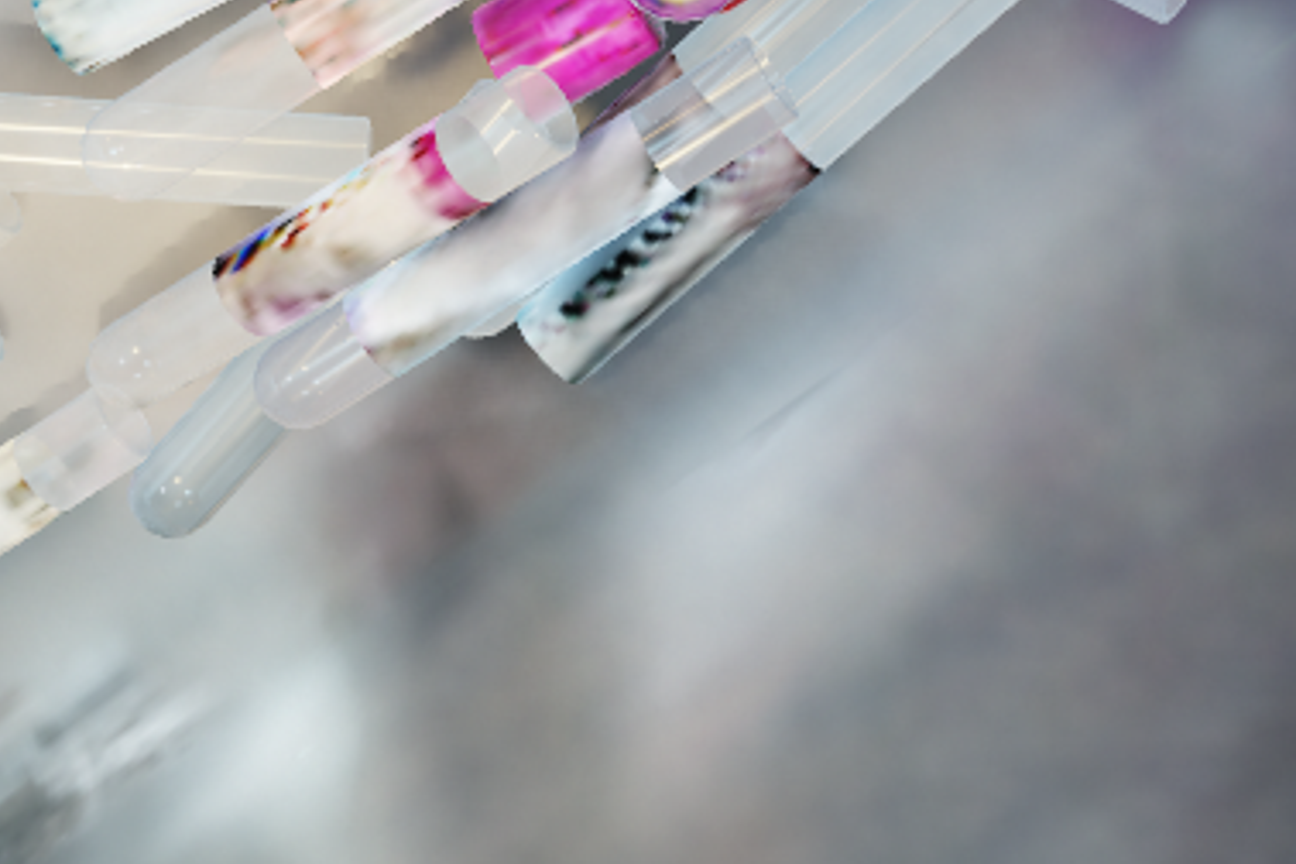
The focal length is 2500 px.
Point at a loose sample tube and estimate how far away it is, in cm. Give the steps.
Position in the image: (601, 210)
Edges: (260, 410), (777, 71)
Size in pixels = sqrt((777 - 260)**2 + (410 - 71)**2) = 618 px
Real size ~ 7.8 cm
Depth = focal length * real size / size in pixels = 2500 * 7.8 / 618 = 31.6 cm
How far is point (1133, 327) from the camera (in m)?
0.251
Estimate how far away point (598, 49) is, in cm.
30.1
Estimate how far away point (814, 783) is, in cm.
23.0
